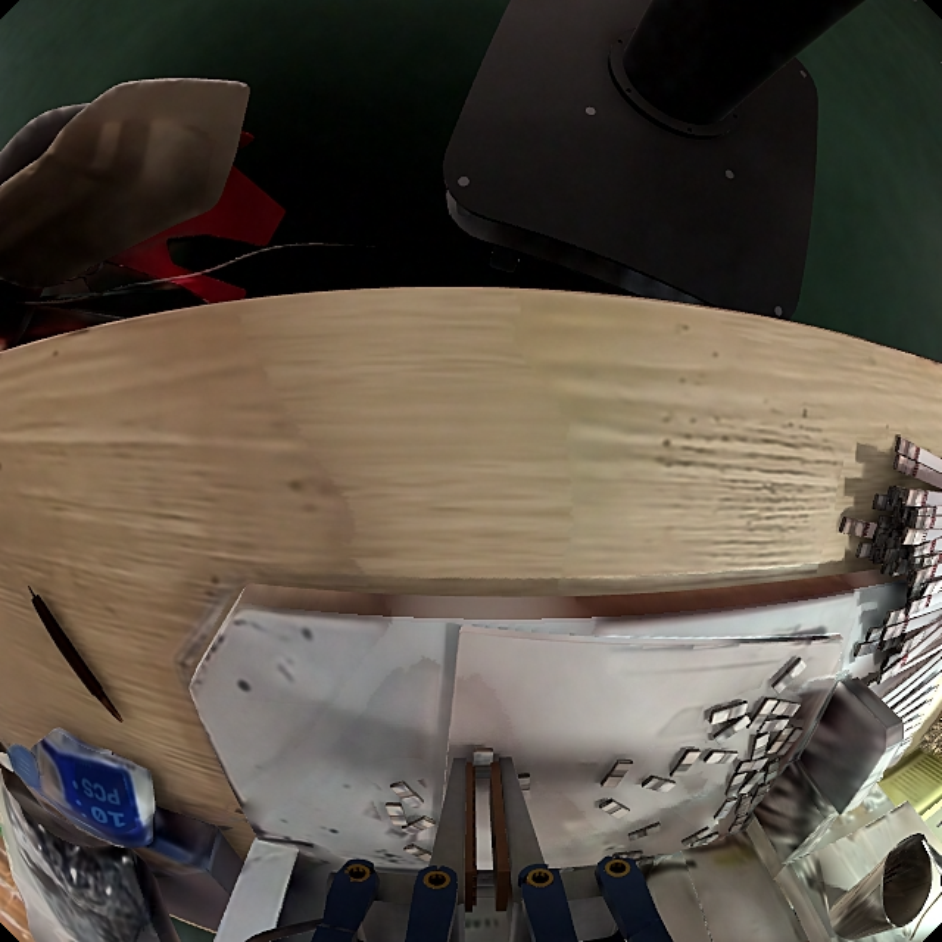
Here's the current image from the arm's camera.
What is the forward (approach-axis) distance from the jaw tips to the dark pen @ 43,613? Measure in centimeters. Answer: Approx. 1.0 cm
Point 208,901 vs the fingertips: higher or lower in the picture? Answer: Lower
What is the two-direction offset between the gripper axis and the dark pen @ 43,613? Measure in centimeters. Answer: Left: 21.3 cm; up: 4.0 cm
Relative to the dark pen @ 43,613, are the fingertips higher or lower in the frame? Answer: Lower
